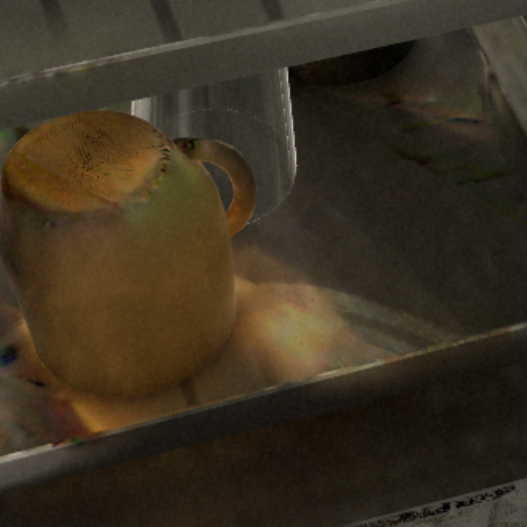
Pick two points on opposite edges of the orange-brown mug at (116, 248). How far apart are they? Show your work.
Physical size ≈ 10.7 cm
Endpoints: (90, 393), (141, 118)
Apparent size = √((141 - 90)² + (393 - 118)²) = 280 px
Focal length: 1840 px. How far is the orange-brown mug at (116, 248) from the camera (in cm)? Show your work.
Depth = focal length · physical size / apparent size = 1840 · 10.7 / 280 = 70.3 cm
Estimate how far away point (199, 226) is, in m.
0.675
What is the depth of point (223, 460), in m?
0.724
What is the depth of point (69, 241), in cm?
65.1
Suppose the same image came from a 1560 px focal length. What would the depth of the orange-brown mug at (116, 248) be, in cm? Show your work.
Depth = focal length · physical size / apparent size = 1560 · 10.7 / 280 = 59.6 cm
